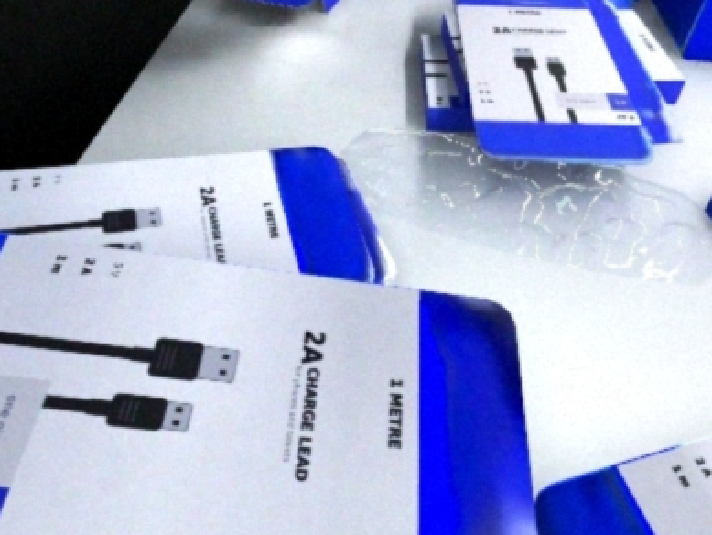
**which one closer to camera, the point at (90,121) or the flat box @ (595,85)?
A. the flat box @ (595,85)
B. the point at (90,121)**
A

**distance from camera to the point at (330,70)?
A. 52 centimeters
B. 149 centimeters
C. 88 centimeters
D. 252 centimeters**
A

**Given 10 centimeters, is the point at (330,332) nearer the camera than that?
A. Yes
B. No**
B

